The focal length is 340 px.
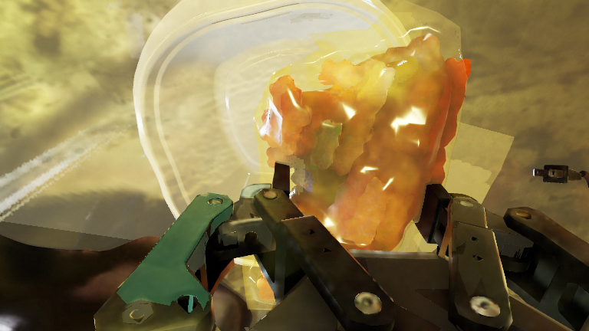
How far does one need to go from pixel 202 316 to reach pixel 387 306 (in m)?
0.039

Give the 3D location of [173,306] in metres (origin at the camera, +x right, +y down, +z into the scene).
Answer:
(-0.026, 0.031, 0.073)

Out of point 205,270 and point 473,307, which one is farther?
point 205,270

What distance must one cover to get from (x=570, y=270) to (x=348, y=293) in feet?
0.246

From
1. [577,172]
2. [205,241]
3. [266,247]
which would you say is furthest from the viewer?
[577,172]

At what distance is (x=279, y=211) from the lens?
0.110m

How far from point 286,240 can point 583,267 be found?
0.279 ft

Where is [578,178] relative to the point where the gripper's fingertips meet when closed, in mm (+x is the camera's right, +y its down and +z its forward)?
(218, 7, 117)

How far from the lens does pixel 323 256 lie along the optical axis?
84mm

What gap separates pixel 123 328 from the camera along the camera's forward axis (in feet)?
0.222

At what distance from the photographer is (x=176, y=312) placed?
0.234 ft

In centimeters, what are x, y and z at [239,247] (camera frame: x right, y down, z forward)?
(-1.9, 2.9, 11.8)

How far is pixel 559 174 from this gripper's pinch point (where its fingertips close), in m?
0.219

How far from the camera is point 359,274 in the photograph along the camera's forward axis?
0.259 feet

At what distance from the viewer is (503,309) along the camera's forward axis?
72 millimetres

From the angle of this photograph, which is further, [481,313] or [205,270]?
[205,270]

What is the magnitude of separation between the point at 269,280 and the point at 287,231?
30 millimetres

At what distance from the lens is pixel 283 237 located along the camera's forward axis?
0.318ft

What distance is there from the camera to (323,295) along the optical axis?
0.078 metres

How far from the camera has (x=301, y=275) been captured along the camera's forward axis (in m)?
0.103

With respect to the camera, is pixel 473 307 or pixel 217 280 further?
pixel 217 280

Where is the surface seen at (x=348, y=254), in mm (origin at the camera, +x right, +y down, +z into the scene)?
(14, 23, 85)

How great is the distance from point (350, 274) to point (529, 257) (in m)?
0.085

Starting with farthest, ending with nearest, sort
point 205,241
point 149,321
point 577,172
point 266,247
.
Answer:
point 577,172, point 266,247, point 205,241, point 149,321

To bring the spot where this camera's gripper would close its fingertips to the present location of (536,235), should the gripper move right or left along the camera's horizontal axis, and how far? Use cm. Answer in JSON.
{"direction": "right", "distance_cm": 5.4}

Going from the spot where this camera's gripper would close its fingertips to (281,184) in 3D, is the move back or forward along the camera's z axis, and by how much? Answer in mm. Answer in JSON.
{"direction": "back", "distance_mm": 39}
